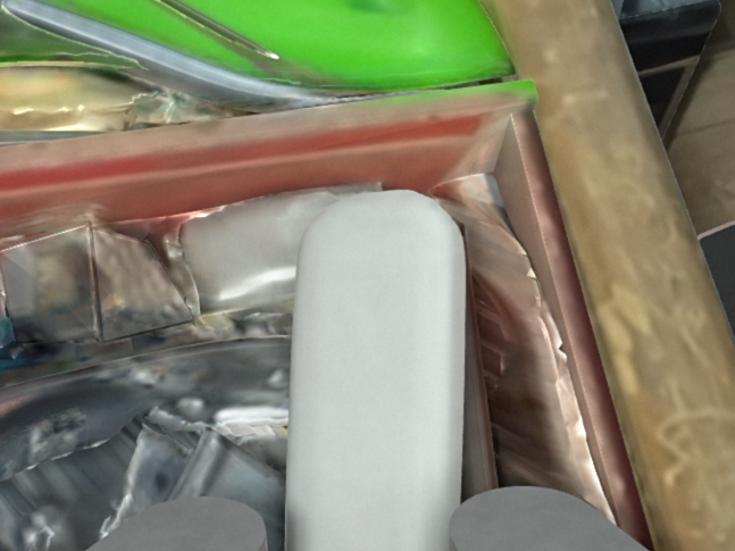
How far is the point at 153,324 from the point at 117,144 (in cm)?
3.0

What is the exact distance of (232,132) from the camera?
0.615ft

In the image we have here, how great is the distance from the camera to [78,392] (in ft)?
0.596

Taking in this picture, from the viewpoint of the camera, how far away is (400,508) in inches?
6.24

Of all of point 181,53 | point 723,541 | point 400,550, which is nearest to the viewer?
point 400,550

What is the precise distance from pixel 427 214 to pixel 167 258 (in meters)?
0.054

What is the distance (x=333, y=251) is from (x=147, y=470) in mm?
45

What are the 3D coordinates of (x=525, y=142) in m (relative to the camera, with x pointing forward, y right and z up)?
(0.192, 0.026, 0.022)

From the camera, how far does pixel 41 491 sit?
0.179 m

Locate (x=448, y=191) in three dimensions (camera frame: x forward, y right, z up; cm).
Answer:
(21.0, 1.5, 1.5)

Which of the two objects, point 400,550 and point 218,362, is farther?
point 218,362

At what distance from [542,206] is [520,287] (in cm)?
1.4

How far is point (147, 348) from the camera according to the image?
191 mm

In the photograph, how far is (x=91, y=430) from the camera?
0.187 m

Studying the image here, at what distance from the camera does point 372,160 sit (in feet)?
0.652

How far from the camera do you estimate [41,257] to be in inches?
7.37

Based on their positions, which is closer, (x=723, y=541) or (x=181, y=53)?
(x=723, y=541)
